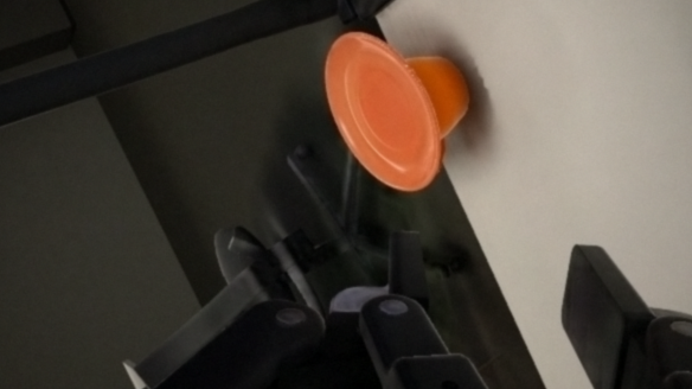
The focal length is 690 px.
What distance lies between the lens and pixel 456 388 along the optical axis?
0.095 metres

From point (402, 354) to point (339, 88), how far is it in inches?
12.84

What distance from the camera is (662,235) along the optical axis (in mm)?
330

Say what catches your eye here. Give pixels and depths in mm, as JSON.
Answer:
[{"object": "orange round dish", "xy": [389, 140], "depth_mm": 409}]

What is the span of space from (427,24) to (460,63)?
32 mm

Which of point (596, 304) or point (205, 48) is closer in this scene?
point (596, 304)

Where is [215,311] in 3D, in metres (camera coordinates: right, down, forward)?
(-0.313, 0.279, 1.657)

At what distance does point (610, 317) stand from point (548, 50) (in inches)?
8.87

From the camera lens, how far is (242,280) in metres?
1.699

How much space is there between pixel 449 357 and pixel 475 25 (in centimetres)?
29.8

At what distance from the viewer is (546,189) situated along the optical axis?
15.02 inches

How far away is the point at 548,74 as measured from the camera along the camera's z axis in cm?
34.5

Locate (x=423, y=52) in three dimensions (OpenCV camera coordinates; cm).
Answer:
(4.7, -8.5, 41.8)

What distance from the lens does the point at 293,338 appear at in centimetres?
11.2

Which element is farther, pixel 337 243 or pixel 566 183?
pixel 337 243

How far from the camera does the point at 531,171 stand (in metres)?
0.385

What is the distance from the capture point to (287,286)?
179.4 centimetres

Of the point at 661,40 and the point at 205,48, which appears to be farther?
the point at 205,48
